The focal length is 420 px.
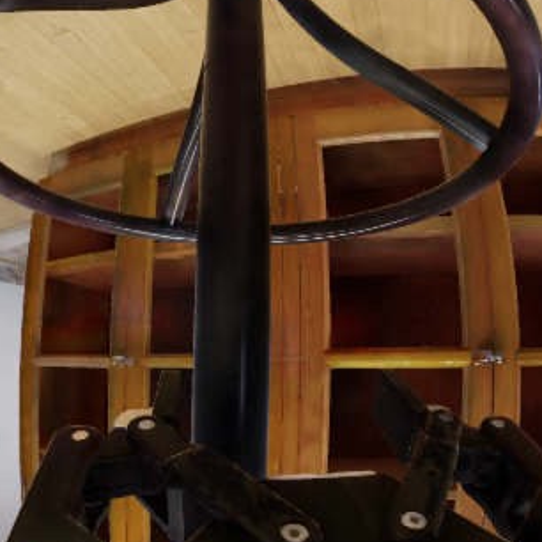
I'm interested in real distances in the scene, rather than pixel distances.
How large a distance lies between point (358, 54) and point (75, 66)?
1.023m

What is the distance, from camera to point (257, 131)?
0.710 feet

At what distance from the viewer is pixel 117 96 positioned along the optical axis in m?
1.134

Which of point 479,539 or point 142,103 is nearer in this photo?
point 479,539

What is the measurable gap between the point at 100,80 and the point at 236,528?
1235 mm

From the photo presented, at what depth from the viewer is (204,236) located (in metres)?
0.202

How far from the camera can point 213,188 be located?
0.205 m

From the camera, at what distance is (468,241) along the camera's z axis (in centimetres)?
88.6

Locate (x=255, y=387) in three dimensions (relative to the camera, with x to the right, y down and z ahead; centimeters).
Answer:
(-0.6, 5.2, 18.5)

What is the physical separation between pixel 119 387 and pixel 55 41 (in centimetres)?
93.0

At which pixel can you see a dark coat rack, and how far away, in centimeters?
[234,422], 17.7 centimeters

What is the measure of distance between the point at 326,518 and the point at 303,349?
2.825ft

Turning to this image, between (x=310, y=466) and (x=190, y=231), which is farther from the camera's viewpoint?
(x=310, y=466)

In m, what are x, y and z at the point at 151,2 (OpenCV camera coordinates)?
(-0.056, -0.144, 0.187)

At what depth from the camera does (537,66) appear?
0.133 metres

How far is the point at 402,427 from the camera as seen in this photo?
13.7 centimetres

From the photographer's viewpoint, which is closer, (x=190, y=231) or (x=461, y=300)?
(x=190, y=231)

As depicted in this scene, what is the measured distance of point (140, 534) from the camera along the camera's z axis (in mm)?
922
